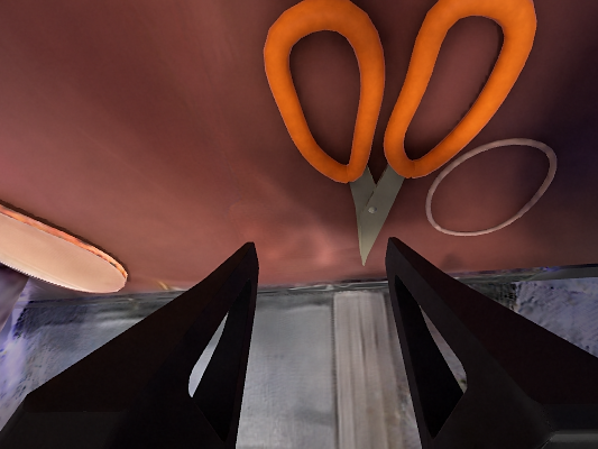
What is the distance between the camera and the ring at pixel (540, 144)? Reply in plain English.
It's roughly 13.3 cm from the lens.

how far away is the wooden rice paddle at pixel (12, 243) from the camera in this shot
Reply in plain English.
It's about 20.5 cm away.

What's the distance to the orange handled scissors at pixel (361, 180) from the camera position? Reply in plain English.
About 15.6 cm.

Need the farther of the spot at (48, 258) and the spot at (406, 262) from the camera. Reply in plain English.
the spot at (48, 258)

